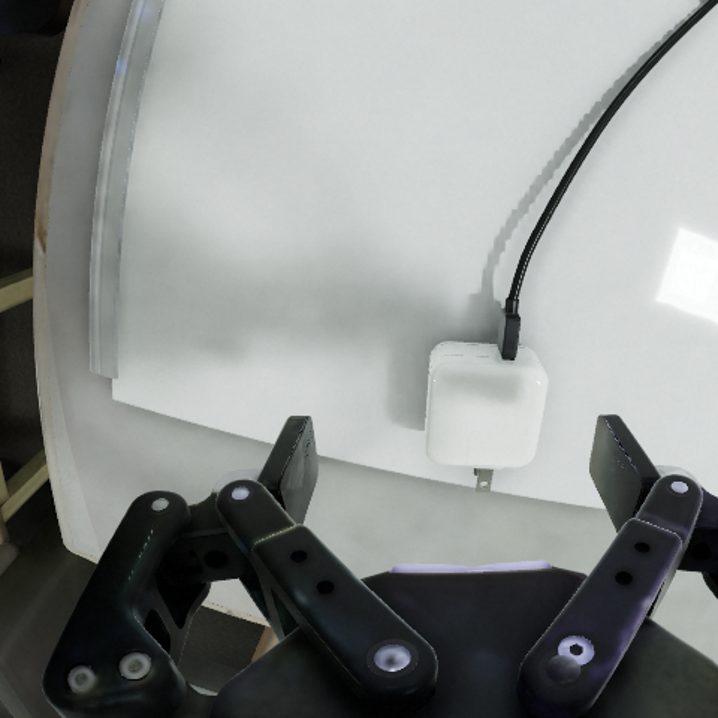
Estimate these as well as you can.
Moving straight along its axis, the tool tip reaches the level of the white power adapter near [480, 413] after 2 cm.
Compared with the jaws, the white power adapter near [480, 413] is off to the right.
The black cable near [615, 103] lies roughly 13 cm from the fingertips.
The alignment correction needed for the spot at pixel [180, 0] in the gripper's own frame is 11 cm left and 16 cm up.
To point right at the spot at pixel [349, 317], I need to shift 4 cm left and 2 cm up.
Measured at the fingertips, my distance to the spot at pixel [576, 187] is 10 cm.
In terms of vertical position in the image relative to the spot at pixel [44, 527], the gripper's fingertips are further up.
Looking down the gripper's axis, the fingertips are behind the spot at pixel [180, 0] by 5 cm.
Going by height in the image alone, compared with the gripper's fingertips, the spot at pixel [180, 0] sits higher.
